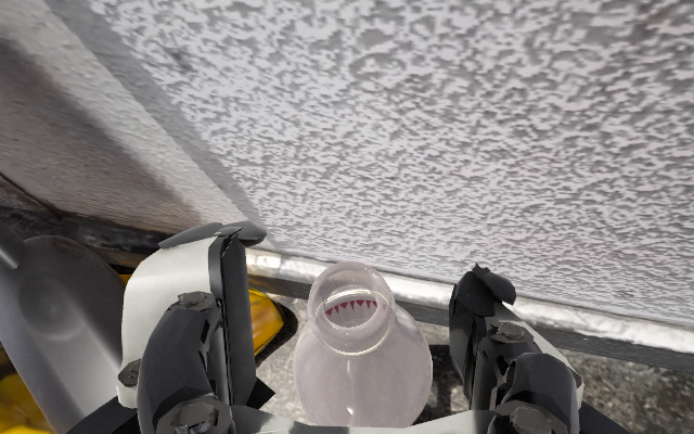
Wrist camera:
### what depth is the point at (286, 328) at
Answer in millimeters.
Roughly 446 millimetres from the viewpoint.

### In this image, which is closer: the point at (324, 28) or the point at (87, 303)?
I'd say the point at (324, 28).

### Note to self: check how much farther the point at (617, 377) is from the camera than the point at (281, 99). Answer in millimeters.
Depth difference is 189 millimetres.

